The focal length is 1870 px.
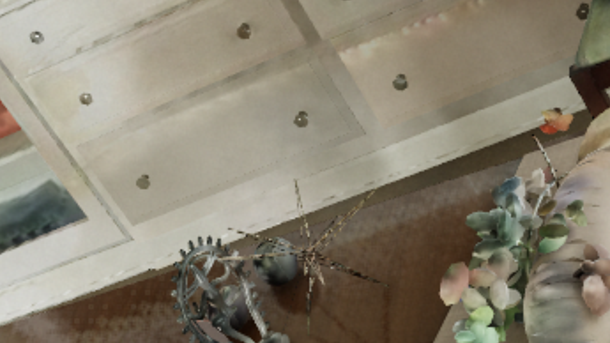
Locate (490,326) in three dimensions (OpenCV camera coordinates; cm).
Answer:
(22.6, 18.8, 226.5)

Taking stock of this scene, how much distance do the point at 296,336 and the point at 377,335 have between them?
146mm

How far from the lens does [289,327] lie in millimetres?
2589

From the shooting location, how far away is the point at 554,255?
2254mm

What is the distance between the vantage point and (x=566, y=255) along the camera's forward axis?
2.251 metres

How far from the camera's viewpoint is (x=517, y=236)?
2.322 metres

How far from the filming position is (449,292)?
2257 millimetres

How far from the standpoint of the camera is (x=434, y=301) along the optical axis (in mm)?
2458

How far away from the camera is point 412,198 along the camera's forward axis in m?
2.681

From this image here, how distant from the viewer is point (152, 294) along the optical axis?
2.857 meters

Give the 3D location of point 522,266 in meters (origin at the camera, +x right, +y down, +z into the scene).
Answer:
(0.269, 0.117, 2.312)
